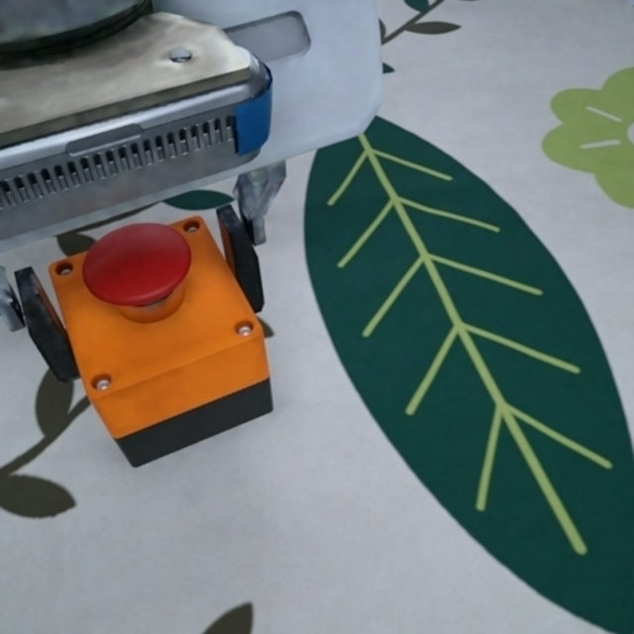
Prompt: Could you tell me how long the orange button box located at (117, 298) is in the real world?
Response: It measures roughly 10 centimeters.

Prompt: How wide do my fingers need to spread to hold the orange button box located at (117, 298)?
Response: roughly 7 centimeters

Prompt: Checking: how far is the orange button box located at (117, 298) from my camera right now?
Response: It's roughly 25 centimeters from the lens.

